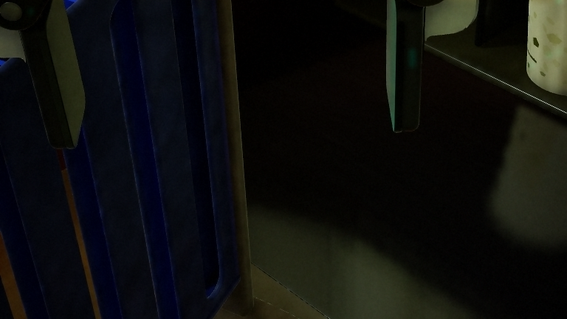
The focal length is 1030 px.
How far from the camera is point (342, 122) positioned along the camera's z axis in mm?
651

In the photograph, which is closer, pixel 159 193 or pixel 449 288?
pixel 159 193

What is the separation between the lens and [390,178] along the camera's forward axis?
60.9 centimetres

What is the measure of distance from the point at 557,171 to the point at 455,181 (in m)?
0.062

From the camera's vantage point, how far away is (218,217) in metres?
0.449

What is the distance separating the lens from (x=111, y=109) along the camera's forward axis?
343mm

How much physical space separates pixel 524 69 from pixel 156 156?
36.5 cm

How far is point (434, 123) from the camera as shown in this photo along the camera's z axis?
64.7 centimetres

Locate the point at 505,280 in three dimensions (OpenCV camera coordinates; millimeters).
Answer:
(117, 64, 543)

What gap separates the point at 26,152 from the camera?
30.6 cm

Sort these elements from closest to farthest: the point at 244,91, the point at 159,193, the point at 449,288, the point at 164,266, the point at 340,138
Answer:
the point at 159,193 → the point at 164,266 → the point at 449,288 → the point at 340,138 → the point at 244,91

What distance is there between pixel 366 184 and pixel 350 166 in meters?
0.019

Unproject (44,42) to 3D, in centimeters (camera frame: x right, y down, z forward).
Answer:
(-5.5, -2.7, 23.6)

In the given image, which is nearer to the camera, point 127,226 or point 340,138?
point 127,226

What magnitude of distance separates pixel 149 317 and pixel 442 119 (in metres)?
0.295

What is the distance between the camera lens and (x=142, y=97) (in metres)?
0.381

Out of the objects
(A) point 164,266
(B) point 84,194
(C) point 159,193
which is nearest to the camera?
(B) point 84,194

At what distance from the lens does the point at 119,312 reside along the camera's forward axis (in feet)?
1.360

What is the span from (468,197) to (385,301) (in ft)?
0.312

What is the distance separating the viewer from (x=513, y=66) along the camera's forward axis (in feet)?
2.238

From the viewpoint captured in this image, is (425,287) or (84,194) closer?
(84,194)

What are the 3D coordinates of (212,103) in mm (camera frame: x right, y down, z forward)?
(-28, -22, 411)

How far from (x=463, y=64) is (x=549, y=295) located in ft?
0.670
